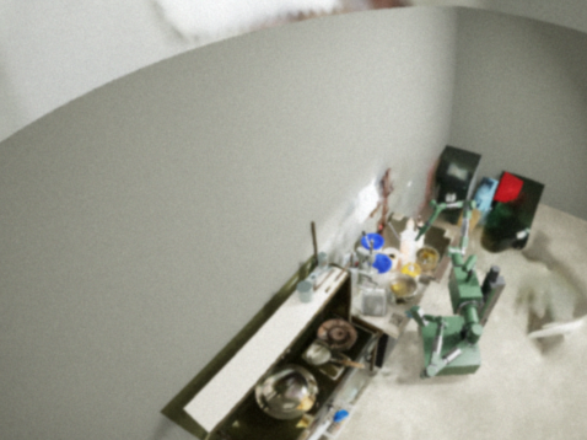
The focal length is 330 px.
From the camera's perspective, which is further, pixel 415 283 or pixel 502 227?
pixel 502 227

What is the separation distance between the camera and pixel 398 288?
2330 millimetres

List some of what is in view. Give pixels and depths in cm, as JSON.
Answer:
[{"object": "metal cutter press", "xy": [370, 269], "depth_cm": 211.3}, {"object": "skimmer", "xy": [323, 357], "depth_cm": 192.5}, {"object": "burner ring", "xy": [343, 322], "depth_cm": 215.4}, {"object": "wok", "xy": [295, 398], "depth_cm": 163.4}, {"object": "small container", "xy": [305, 295], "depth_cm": 171.2}, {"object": "small pot", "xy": [429, 264], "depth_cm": 245.3}]

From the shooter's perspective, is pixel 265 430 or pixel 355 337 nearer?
pixel 265 430

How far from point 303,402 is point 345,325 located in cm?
64.8

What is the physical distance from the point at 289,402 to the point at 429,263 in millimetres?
1612

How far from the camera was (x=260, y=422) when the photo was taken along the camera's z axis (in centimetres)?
166.7

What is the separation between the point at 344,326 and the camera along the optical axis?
2.131 meters

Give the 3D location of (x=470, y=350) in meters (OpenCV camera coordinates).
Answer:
(1.508, 1.105, 2.332)

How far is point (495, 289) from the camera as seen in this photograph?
1.883 meters

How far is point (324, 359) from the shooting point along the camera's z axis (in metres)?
1.907

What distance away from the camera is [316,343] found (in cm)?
198.6

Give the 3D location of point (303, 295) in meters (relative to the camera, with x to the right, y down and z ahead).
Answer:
(0.056, 0.404, 1.712)

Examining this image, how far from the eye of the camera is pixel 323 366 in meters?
1.914

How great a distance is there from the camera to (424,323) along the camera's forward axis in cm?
192.8

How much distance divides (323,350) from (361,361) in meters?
0.282

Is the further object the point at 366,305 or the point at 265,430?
the point at 366,305

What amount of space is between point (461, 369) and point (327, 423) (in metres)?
1.304
